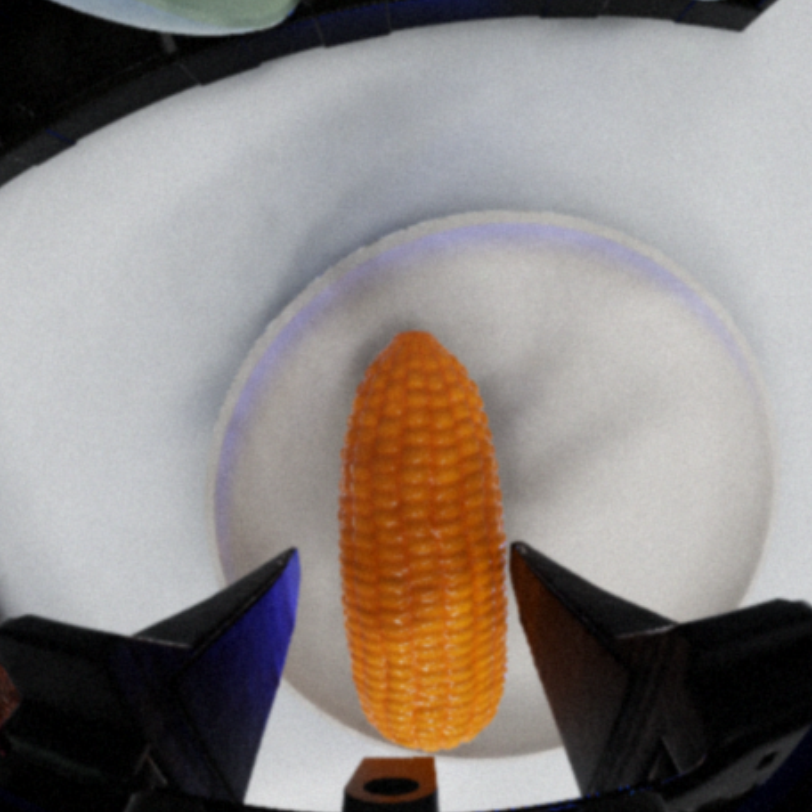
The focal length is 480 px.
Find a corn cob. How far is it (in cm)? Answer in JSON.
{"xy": [415, 451], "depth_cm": 11.7}
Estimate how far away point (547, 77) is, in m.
0.15
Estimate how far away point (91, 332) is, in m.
0.16
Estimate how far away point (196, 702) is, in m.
0.07
